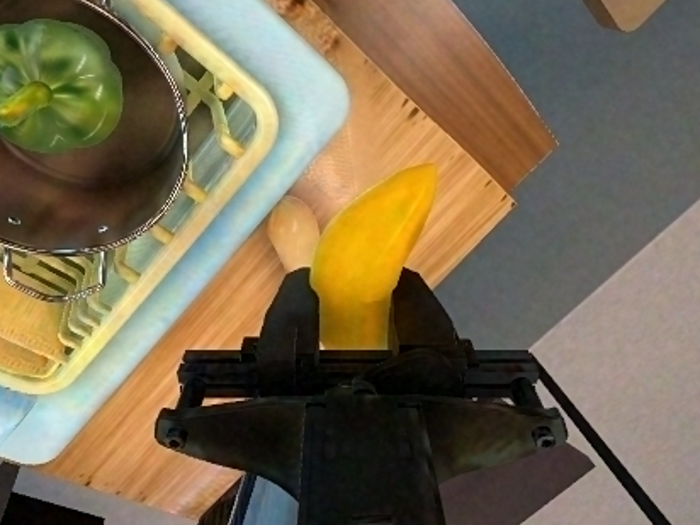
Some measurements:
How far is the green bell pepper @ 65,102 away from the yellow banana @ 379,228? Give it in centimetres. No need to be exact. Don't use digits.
twelve centimetres
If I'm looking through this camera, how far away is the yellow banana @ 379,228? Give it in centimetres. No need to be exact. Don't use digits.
fifteen centimetres
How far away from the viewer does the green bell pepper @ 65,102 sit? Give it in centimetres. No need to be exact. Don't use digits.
eighteen centimetres
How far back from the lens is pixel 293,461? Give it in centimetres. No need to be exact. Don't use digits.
thirteen centimetres
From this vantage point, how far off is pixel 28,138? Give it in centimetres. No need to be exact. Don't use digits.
eighteen centimetres
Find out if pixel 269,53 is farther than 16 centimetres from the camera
yes
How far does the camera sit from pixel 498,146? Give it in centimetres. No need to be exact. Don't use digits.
thirty-five centimetres
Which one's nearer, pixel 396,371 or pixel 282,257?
pixel 396,371
